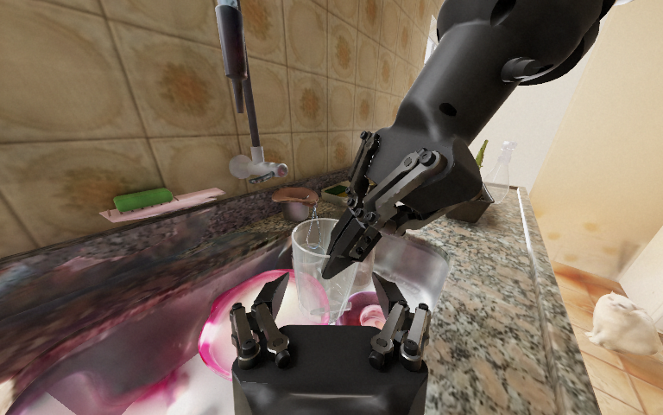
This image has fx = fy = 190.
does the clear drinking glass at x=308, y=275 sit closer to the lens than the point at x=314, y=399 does No.
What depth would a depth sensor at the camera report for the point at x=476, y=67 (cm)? 9.1 cm.
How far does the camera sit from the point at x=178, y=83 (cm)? 32.8 cm.
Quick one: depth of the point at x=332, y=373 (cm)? 8.7 cm.
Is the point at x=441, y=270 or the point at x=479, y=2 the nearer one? The point at x=479, y=2.
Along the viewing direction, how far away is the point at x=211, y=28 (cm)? 34.2 cm.
